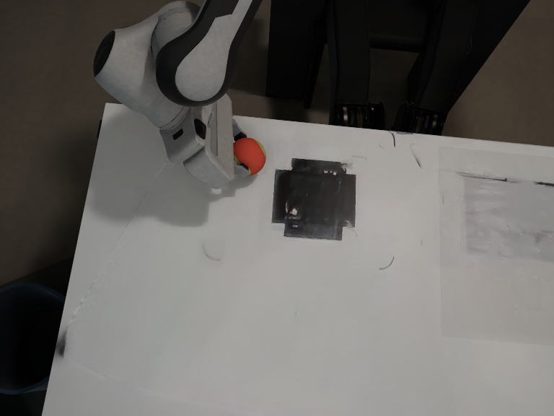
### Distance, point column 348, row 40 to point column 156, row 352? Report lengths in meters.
approx. 0.86 m

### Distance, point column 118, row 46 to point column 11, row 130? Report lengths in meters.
approx. 1.26 m

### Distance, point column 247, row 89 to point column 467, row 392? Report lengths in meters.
approx. 1.31 m

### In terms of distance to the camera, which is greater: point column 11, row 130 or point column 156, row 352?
point column 11, row 130

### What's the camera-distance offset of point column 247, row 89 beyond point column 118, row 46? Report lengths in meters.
approx. 1.16 m

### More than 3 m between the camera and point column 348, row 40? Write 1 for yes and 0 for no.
0

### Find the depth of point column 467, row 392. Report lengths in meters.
approx. 0.88 m

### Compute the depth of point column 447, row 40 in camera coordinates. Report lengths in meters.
approx. 1.33 m

